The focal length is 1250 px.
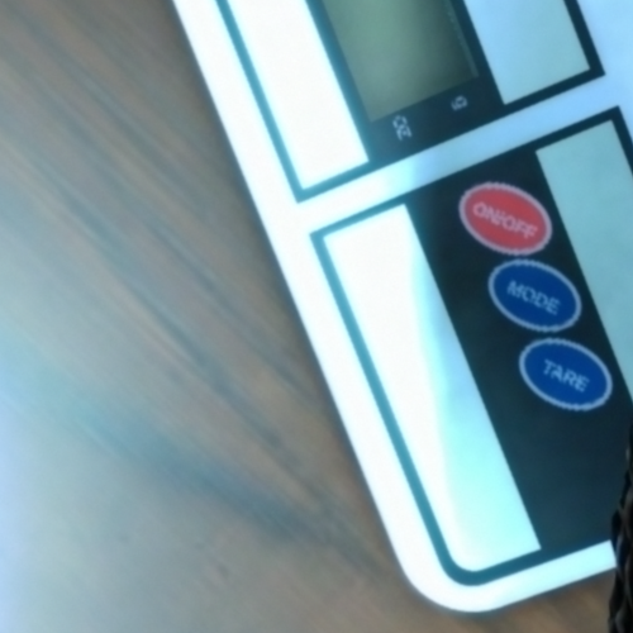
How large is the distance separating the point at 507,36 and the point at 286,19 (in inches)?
1.47

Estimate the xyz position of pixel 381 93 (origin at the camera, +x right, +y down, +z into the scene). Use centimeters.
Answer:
(1.1, -3.9, 22.1)

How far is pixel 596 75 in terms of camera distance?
0.213 m

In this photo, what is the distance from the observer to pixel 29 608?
232 millimetres

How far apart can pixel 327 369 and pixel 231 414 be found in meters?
0.023

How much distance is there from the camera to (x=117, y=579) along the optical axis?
9.13 inches

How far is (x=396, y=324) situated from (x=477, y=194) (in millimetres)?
26

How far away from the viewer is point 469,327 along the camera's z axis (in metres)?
0.216

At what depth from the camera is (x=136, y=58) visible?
23.3 centimetres

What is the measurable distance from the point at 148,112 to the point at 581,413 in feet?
0.314

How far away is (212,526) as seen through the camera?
0.232 meters

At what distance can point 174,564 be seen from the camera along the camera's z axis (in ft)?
0.762

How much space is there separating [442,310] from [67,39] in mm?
86

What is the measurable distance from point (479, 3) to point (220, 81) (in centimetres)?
4.6

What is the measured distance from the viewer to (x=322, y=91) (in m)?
0.217

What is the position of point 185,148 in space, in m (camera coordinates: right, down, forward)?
(-0.024, -0.031, 0.233)

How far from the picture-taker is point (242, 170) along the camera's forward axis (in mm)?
225

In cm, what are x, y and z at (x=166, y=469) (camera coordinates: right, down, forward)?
(-2.8, 2.9, 23.2)
